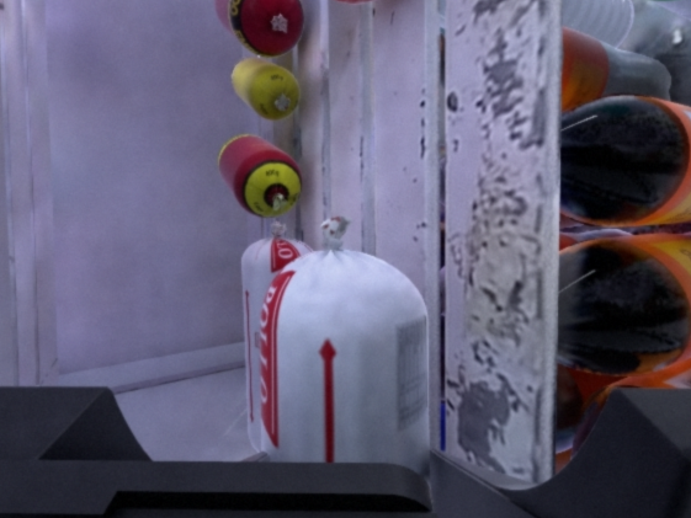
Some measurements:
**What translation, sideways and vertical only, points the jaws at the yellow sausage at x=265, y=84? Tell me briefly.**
Correction is 2.8 inches to the left and 5.8 inches up.

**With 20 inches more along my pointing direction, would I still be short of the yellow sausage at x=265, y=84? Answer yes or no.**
no

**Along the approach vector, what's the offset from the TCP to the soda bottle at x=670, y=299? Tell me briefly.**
Roughly 3.3 inches.

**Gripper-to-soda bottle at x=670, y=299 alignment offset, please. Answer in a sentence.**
7.2 inches to the right and 0.9 inches up should do it.

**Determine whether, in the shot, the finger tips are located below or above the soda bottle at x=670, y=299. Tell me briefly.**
In the shot, the finger tips are below the soda bottle at x=670, y=299.

